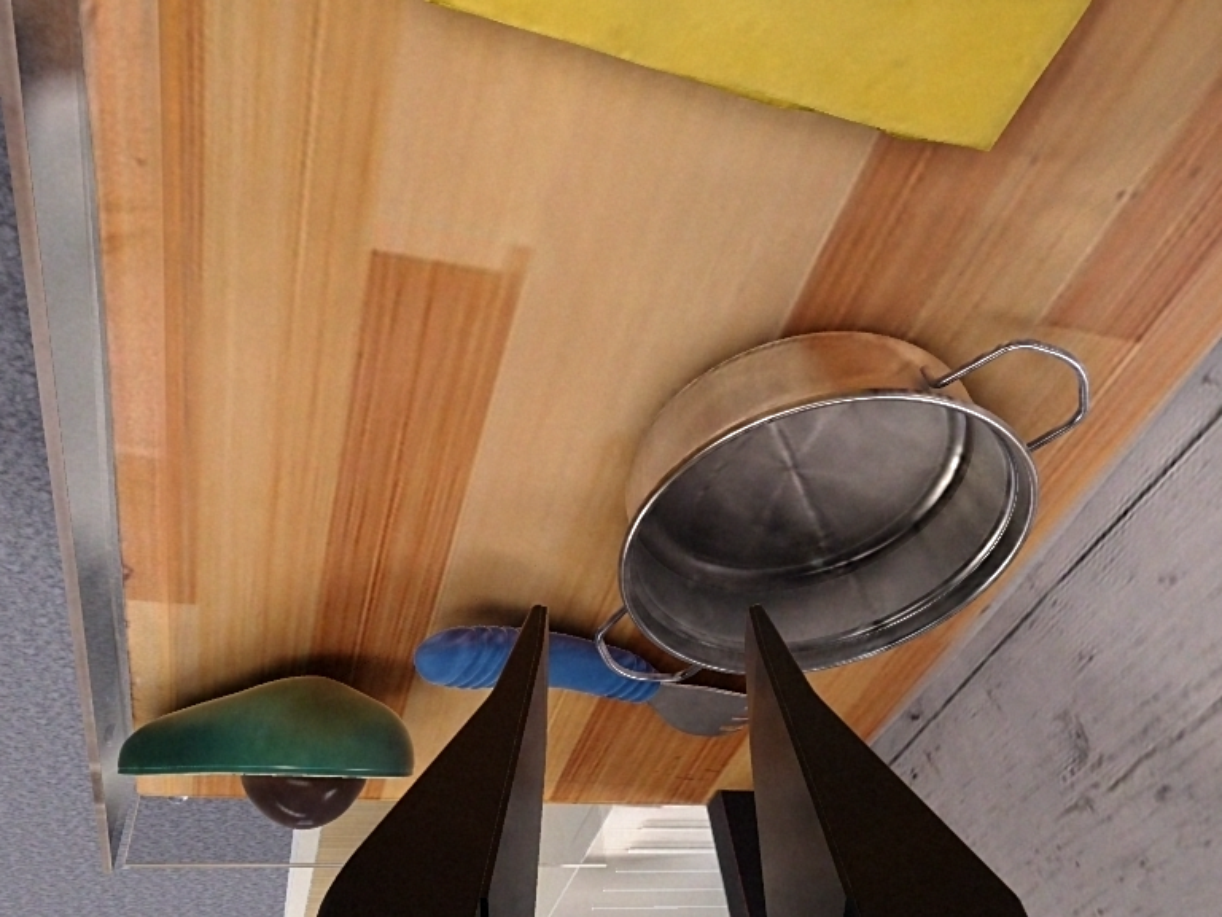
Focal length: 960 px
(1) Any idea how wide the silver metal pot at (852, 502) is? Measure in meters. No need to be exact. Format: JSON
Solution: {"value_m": 0.10}
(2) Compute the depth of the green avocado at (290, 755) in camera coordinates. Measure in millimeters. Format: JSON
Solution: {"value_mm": 242}
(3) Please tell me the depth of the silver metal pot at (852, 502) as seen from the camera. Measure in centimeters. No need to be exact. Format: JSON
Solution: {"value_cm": 26}
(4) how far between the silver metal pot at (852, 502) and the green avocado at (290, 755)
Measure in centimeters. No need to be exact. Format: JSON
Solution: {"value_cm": 16}
